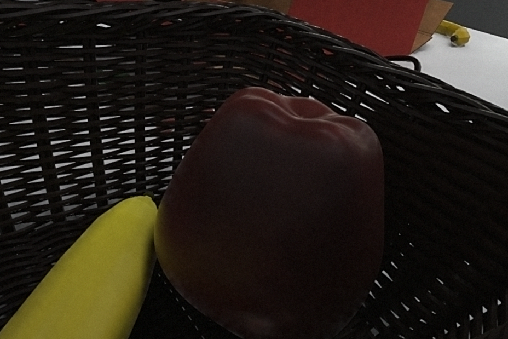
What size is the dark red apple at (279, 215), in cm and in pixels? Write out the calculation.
Physical size ≈ 7.3 cm
Edges: (224, 327), (332, 110)
Apparent size = sqrt((332 - 224)^2 + (327 - 110)^2) = 242 px
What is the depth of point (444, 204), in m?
0.13
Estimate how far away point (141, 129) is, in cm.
17.8
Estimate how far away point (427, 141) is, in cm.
13.9
